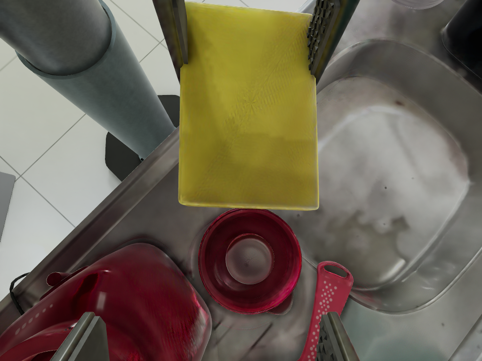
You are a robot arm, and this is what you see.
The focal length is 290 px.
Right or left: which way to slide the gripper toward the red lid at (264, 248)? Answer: Right
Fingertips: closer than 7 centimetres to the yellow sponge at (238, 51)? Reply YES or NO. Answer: NO
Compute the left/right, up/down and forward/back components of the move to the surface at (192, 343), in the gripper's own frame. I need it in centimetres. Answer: 3.7 centimetres to the left, 15.5 centimetres down and 13.0 centimetres forward
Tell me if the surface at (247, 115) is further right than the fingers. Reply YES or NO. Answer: YES
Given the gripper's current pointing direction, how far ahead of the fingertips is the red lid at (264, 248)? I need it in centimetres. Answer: 22.7 centimetres
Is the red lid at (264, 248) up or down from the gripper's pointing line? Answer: Down
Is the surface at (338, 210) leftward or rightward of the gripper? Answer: Right
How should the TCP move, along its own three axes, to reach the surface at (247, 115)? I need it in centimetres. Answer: 1.5 centimetres to the right, 7.7 centimetres up and 6.8 centimetres forward
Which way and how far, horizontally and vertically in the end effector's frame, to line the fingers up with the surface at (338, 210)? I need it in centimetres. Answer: 17.9 centimetres to the right and 12.5 centimetres down
